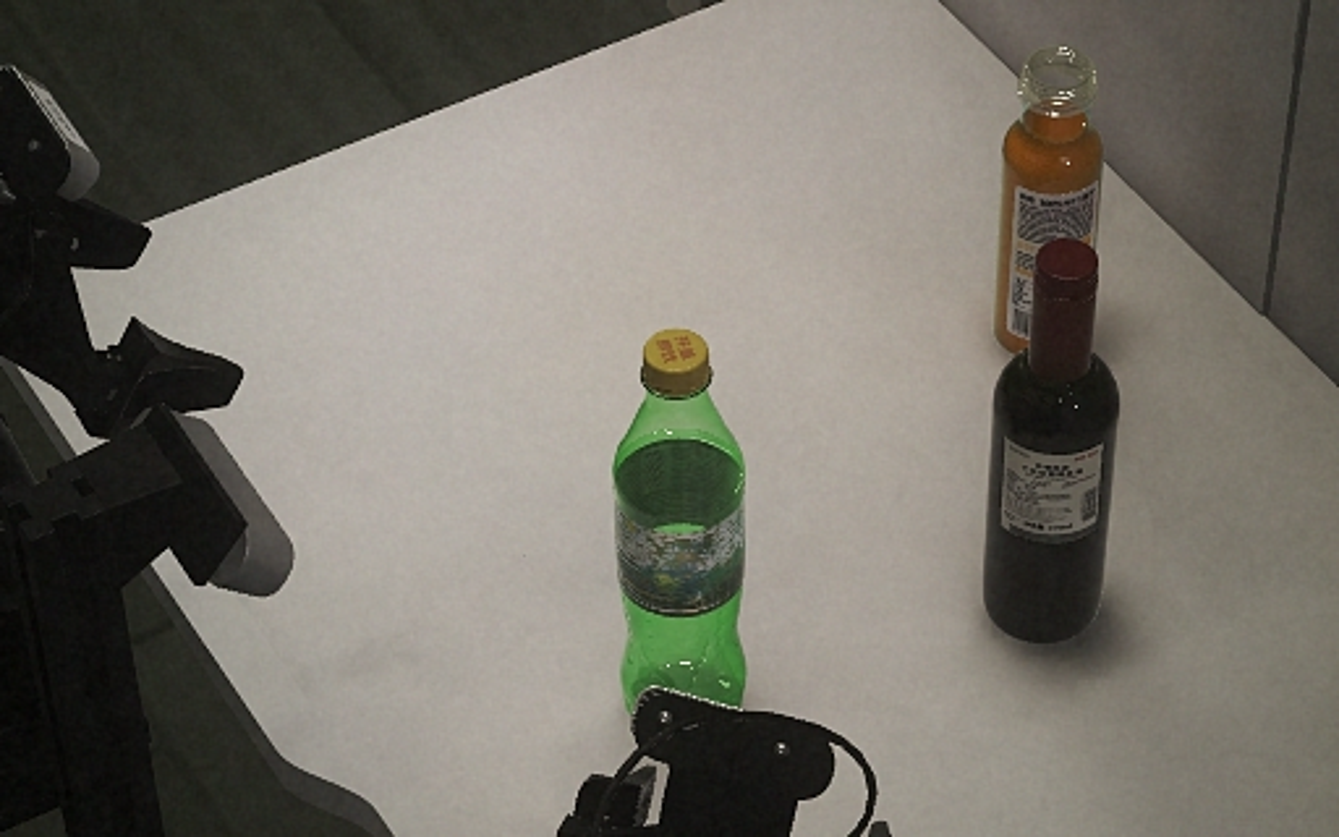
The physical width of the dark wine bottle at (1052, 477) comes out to 0.2 feet.
